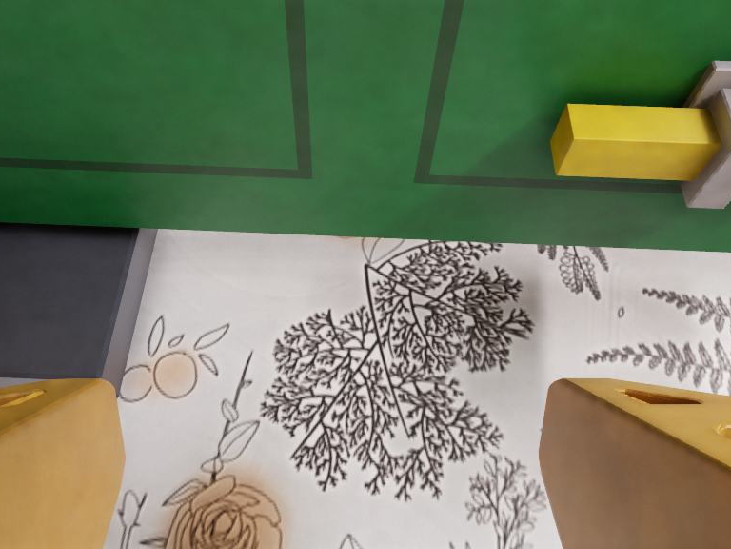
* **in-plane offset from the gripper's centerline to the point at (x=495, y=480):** Right by 4 centimeters / down by 6 centimeters
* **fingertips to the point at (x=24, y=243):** 12 centimeters
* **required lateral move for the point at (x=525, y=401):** Right
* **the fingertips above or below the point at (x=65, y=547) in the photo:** Above
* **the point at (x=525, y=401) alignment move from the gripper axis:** Right by 5 centimeters / down by 5 centimeters
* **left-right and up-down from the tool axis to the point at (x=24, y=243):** Left by 8 centimeters / down by 1 centimeter
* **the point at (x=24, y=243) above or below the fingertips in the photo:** Above
